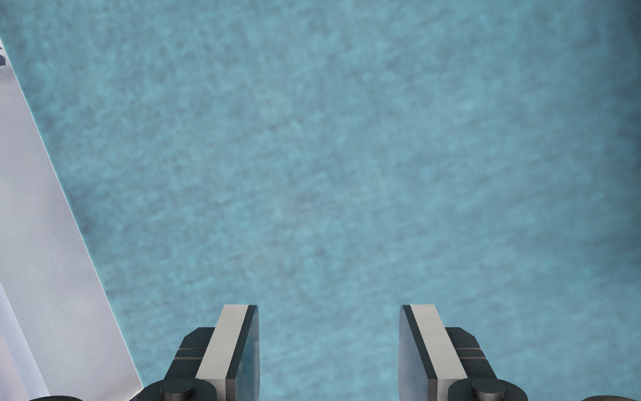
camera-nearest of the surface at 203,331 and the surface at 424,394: the surface at 424,394
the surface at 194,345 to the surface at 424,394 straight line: 5cm
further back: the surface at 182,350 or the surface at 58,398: the surface at 182,350
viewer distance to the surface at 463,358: 14cm
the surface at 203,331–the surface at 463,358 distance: 5cm
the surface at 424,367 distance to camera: 13cm
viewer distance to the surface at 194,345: 14cm
